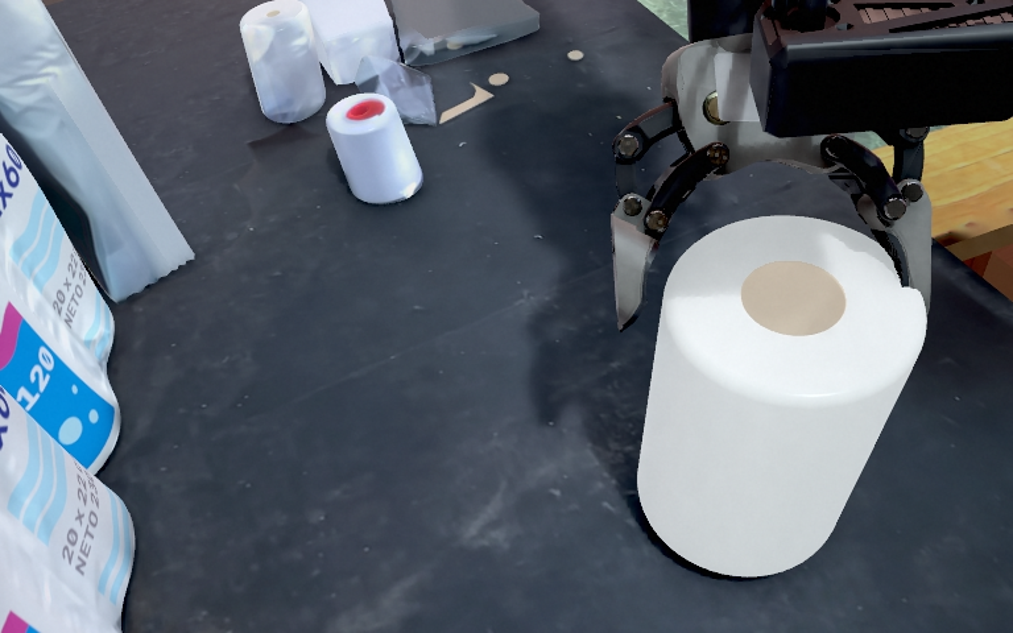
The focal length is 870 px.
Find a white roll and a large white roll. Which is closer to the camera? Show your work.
White roll: pixel (384, 168), depth ≈ 64.5 cm
Large white roll: pixel (770, 441), depth ≈ 33.0 cm
Compare the depths: 33.0 < 64.5
Answer: large white roll
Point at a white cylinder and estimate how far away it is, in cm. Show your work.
Position in the image: (301, 78)
Opposite edges: (250, 68), (317, 54)
Size in pixels = sqrt((317 - 250)^2 + (68 - 54)^2) = 68 px
Real size ≈ 5.8 cm
Distance from the camera = focal length * real size / size in pixels = 870 * 5.8 / 68 = 74.2 cm
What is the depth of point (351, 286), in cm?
60.3
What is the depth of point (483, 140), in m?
0.704
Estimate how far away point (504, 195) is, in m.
0.652
